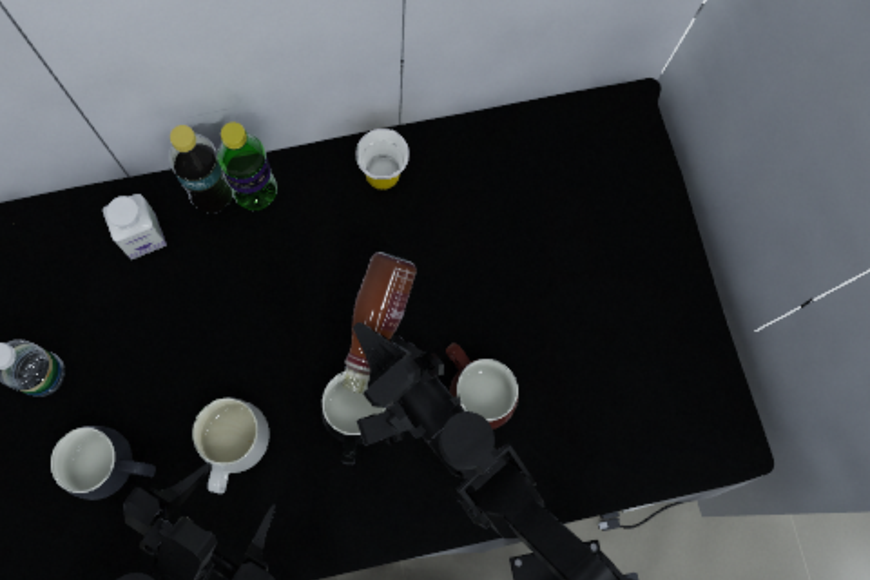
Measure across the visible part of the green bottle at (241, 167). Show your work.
Real size ≈ 6.1 cm
Edge pixels: (224, 175), (266, 156)
Size in pixels = √((266 - 224)² + (175 - 156)²) = 46 px
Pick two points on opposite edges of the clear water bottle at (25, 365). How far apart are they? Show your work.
Real size ≈ 6.1 cm
Edge pixels: (13, 389), (36, 344)
Size in pixels = √((36 - 13)² + (389 - 344)²) = 51 px
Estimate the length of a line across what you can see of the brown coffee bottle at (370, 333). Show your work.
Real size ≈ 16.7 cm
Edge pixels: (352, 391), (396, 257)
Size in pixels = √((396 - 352)² + (391 - 257)²) = 141 px
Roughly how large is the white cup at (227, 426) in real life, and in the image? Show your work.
Real size ≈ 9.8 cm
Edge pixels: (219, 399), (242, 471)
Size in pixels = √((242 - 219)² + (471 - 399)²) = 76 px
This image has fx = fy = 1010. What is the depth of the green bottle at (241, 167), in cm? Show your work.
Depth = focal length × real size / size in pixels = 1010 × 6.1 / 46 = 133.9 cm
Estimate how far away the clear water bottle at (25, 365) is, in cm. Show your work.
Depth = focal length × real size / size in pixels = 1010 × 6.1 / 51 = 120.8 cm
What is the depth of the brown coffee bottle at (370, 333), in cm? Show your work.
Depth = focal length × real size / size in pixels = 1010 × 16.7 / 141 = 119.6 cm
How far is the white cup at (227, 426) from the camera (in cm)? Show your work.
Depth = focal length × real size / size in pixels = 1010 × 9.8 / 76 = 130.2 cm
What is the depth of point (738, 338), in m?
1.509
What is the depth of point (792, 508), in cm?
145.1
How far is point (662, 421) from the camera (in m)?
1.393
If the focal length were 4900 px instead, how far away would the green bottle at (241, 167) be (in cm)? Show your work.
Depth = focal length × real size / size in pixels = 4900 × 6.1 / 46 = 649.8 cm
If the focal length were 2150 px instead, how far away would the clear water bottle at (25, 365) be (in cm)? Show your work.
Depth = focal length × real size / size in pixels = 2150 × 6.1 / 51 = 257.2 cm
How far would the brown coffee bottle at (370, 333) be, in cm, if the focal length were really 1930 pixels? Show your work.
Depth = focal length × real size / size in pixels = 1930 × 16.7 / 141 = 228.6 cm
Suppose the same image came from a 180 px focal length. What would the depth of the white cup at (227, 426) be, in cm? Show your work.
Depth = focal length × real size / size in pixels = 180 × 9.8 / 76 = 23.2 cm
